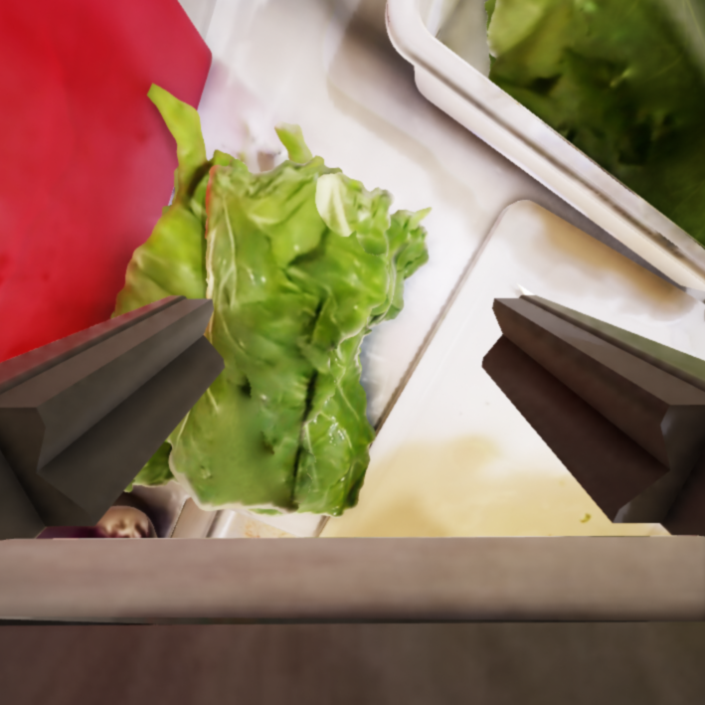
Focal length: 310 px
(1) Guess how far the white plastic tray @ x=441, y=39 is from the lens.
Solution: 20.4 cm
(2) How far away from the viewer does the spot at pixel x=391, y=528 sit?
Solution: 28.3 cm
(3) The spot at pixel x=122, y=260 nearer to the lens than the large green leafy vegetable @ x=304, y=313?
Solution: No
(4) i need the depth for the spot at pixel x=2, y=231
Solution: 13.7 cm
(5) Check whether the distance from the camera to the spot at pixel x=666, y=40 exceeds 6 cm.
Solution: Yes
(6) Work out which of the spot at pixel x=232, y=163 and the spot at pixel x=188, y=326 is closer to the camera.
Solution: The spot at pixel x=188, y=326
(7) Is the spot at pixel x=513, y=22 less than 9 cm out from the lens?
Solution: No
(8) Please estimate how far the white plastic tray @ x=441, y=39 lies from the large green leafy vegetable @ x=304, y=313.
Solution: 20.3 cm
